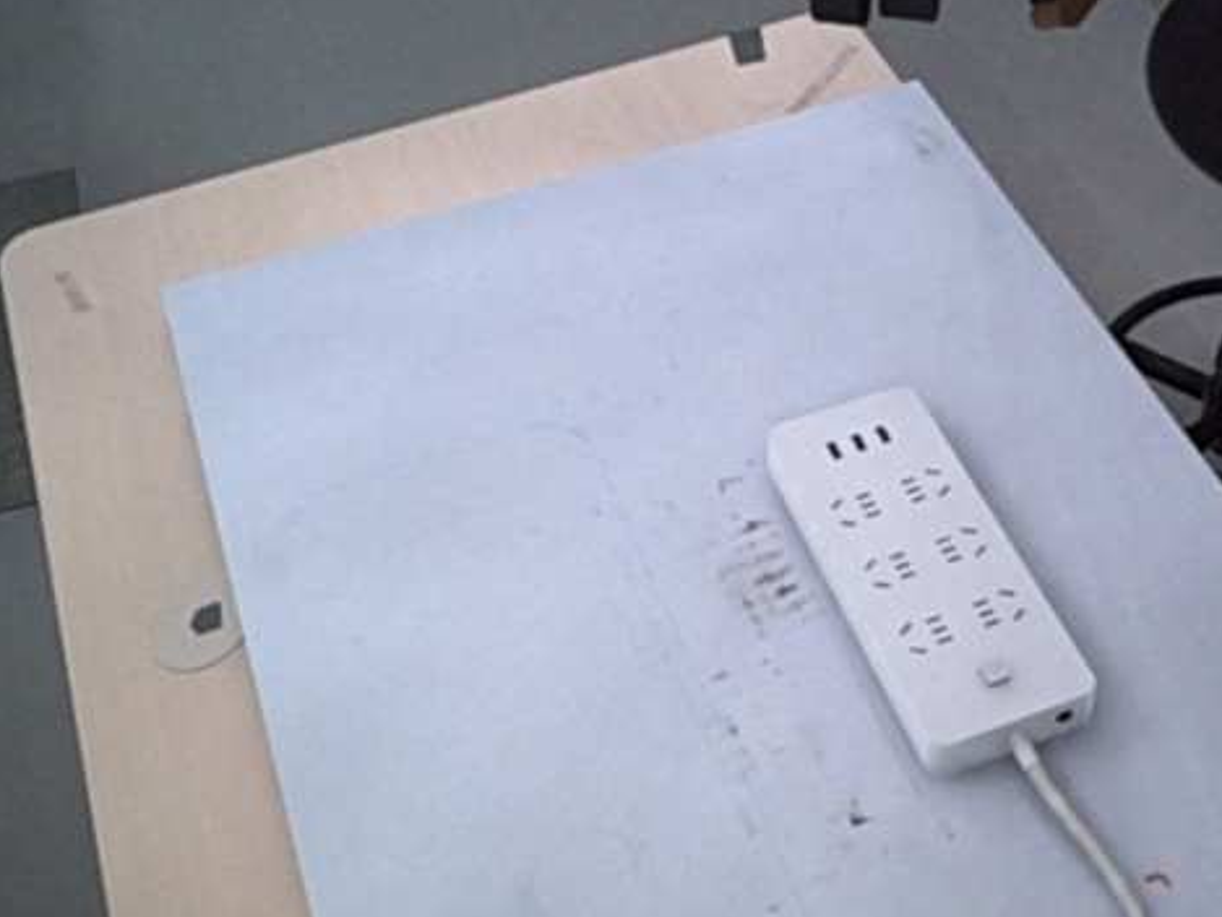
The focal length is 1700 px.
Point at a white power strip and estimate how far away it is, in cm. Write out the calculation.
Pixel: (845, 478)
Endpoints: (850, 624), (1007, 541)
Size in pixels = sqrt((1007 - 850)^2 + (624 - 541)^2) = 178 px
True size ≈ 8.9 cm
Depth = focal length * true size / size in pixels = 1700 * 8.9 / 178 = 85.0 cm
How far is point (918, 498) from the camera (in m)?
0.866
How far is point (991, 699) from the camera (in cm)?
78.7
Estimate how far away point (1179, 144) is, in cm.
133.6
